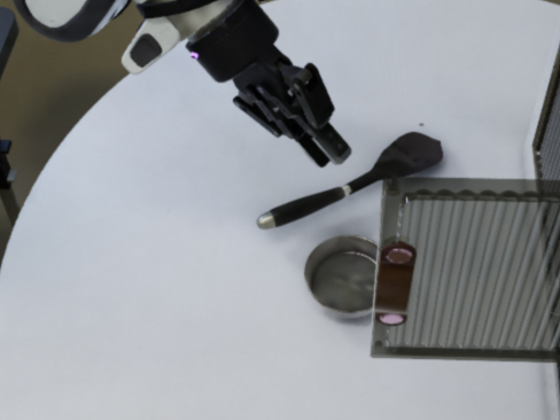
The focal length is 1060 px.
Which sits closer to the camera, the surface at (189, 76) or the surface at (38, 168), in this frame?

surface at (189, 76)

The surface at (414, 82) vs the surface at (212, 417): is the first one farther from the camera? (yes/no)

yes

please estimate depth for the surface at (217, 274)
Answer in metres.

1.14

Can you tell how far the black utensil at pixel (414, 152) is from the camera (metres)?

1.20

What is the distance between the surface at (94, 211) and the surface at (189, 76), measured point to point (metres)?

0.22

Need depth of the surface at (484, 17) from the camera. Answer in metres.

1.34

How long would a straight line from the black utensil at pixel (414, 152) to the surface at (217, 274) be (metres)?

0.27

